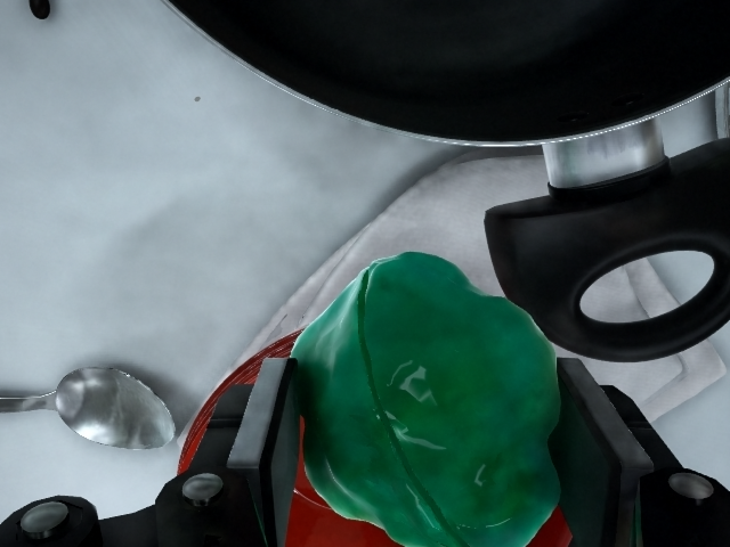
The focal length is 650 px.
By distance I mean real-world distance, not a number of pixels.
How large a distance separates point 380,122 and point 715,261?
0.355 feet

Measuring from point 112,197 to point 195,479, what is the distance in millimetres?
216

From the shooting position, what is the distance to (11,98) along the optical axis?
257 mm

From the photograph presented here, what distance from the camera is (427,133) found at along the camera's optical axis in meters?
0.17

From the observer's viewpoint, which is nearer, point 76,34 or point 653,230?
point 653,230

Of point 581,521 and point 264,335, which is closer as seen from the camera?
point 581,521

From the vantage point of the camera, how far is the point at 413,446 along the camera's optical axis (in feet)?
0.34

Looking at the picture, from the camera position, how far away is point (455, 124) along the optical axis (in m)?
0.19

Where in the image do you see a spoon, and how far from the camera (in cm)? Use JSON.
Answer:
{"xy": [140, 413], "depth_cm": 30.2}

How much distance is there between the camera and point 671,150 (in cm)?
29.0

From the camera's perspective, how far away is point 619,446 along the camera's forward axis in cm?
9.7

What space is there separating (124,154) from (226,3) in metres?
0.08

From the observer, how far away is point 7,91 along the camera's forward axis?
0.26m

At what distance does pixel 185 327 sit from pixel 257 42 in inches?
5.36

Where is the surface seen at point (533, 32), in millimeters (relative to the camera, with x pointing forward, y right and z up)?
(259, 67, 97)

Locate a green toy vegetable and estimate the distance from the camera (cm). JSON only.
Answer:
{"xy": [496, 366], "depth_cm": 10.9}

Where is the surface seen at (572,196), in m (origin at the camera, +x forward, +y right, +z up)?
(0.188, 0.060, 0.022)

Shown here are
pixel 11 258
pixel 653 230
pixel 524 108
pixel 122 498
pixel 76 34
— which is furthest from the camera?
pixel 122 498

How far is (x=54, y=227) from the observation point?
0.907 ft
